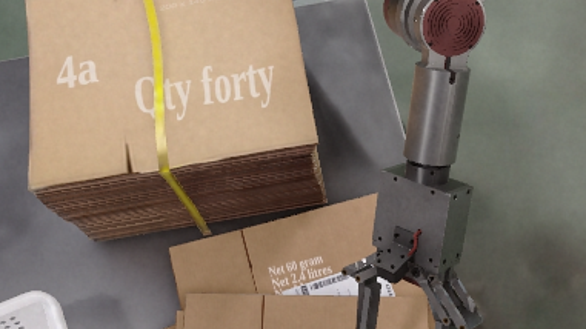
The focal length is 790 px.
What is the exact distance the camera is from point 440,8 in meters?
0.687

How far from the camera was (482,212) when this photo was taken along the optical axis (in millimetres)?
1841

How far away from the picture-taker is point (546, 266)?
1.781 m

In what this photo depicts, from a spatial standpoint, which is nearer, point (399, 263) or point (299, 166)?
point (399, 263)

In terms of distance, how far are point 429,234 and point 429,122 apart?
0.107 meters

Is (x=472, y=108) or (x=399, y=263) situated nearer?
(x=399, y=263)

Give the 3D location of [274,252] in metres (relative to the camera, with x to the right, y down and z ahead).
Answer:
(-0.024, 0.113, 1.006)

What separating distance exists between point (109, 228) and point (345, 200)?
309mm

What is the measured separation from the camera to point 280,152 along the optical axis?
828 millimetres

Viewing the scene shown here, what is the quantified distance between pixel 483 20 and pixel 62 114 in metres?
0.443

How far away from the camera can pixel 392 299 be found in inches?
37.96

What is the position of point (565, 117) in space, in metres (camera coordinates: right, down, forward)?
(0.672, -0.116, 1.934)

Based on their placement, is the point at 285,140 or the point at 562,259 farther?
the point at 562,259

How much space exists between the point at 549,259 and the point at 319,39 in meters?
0.923

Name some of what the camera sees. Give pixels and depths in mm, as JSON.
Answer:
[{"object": "white plastic basket", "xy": [45, 311], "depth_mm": 910}]

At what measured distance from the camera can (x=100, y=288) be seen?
1.022 m

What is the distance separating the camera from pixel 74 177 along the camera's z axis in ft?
2.656

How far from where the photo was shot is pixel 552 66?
199.4 cm
